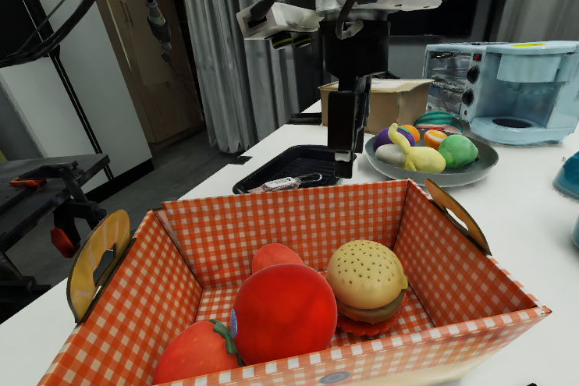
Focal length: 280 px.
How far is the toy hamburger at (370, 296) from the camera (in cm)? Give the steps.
Physical size ≈ 7.6 cm
Edge pixels: (358, 240), (378, 332)
Size in pixels = √((378 − 358)² + (332 − 240)²) = 94 px
Distance = focal length × physical size / size in pixels = 280 × 7.6 / 94 = 22.6 cm
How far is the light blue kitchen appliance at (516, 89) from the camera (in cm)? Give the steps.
Physical size ≈ 21.9 cm
Edge pixels: (516, 42), (516, 145)
Size in pixels = 145 − 42 = 103 px
Distance = focal length × physical size / size in pixels = 280 × 21.9 / 103 = 59.5 cm
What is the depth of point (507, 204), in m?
0.435
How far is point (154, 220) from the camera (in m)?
0.258
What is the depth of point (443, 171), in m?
0.529
